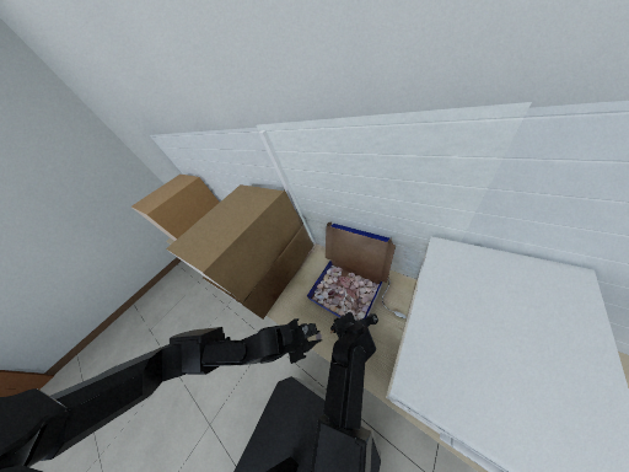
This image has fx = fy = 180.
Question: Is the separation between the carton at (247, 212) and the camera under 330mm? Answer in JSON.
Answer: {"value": false}

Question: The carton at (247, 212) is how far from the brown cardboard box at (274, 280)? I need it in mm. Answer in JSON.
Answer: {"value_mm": 339}

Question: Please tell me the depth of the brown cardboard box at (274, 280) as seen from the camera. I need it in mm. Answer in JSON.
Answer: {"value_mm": 869}

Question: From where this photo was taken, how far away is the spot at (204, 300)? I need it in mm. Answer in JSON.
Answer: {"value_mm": 1960}

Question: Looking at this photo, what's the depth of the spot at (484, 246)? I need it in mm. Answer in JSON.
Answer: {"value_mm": 521}

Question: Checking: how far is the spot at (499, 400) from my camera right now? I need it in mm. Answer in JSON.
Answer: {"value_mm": 325}

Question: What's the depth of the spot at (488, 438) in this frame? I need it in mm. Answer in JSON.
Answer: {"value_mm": 302}

